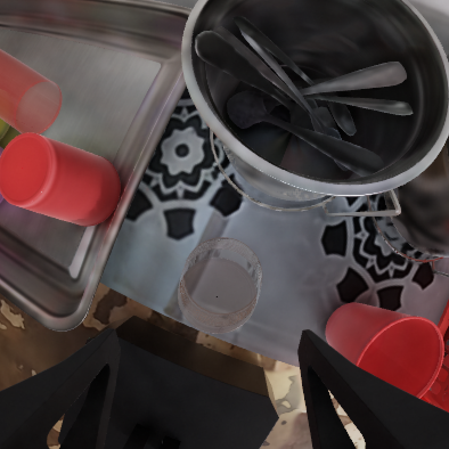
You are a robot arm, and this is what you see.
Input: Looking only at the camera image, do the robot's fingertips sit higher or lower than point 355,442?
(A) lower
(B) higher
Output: (B)
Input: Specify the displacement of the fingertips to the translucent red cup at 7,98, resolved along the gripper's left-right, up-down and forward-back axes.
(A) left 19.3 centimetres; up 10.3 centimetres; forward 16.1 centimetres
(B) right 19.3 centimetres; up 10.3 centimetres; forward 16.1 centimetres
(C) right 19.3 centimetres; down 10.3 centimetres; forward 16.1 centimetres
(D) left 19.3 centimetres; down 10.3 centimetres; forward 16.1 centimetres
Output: (A)
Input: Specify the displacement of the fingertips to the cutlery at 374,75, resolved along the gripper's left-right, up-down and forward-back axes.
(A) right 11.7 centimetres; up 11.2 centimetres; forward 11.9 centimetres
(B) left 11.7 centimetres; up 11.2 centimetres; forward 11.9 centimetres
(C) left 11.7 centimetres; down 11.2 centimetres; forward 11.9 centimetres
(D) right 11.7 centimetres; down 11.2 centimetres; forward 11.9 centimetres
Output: (A)
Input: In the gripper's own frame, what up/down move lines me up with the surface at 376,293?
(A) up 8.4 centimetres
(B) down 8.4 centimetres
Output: (B)
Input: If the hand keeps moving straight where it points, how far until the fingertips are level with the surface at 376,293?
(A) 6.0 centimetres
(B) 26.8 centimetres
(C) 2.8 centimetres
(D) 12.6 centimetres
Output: (D)
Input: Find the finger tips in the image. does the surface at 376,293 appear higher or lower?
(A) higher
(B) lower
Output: (A)
